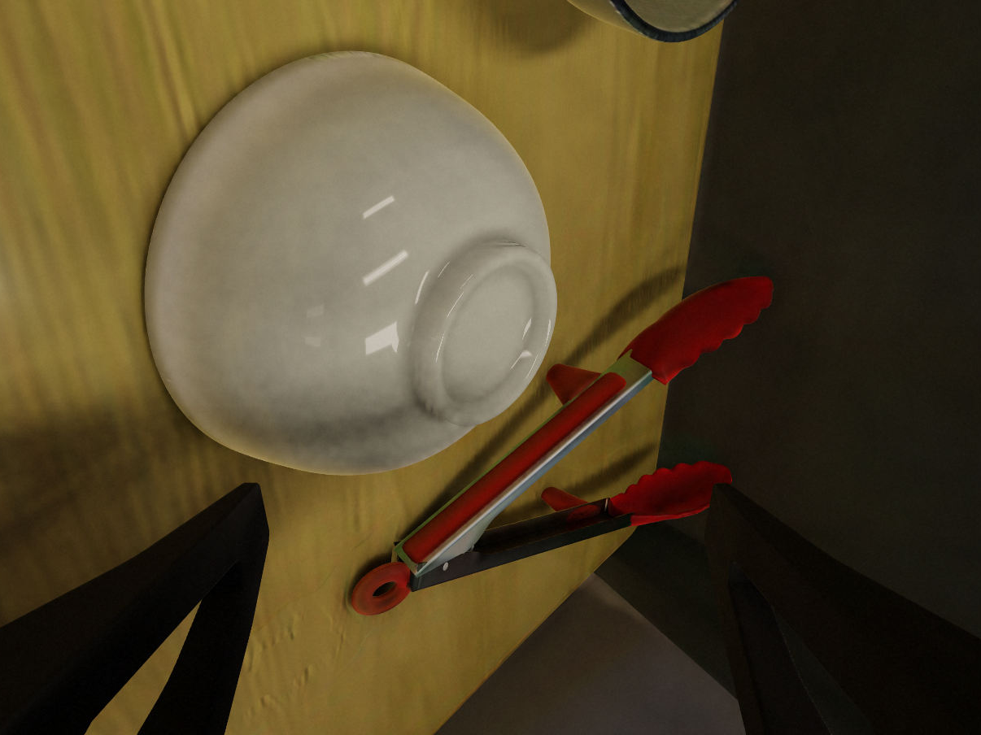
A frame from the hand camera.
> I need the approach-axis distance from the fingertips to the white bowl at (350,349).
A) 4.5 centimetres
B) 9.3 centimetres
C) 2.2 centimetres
A) 4.5 centimetres
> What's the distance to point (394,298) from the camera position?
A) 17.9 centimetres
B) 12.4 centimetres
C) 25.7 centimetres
A) 17.9 centimetres
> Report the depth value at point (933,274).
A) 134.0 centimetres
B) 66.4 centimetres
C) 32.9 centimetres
C) 32.9 centimetres
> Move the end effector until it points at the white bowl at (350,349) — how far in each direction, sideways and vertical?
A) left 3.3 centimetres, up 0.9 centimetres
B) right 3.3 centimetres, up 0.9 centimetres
A) left 3.3 centimetres, up 0.9 centimetres
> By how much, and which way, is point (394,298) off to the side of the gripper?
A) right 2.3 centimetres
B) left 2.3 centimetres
B) left 2.3 centimetres
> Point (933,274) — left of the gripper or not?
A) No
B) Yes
A) No
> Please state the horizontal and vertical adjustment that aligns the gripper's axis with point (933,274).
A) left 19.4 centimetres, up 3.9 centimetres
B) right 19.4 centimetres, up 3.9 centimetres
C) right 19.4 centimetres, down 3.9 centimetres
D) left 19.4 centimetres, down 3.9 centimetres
C) right 19.4 centimetres, down 3.9 centimetres
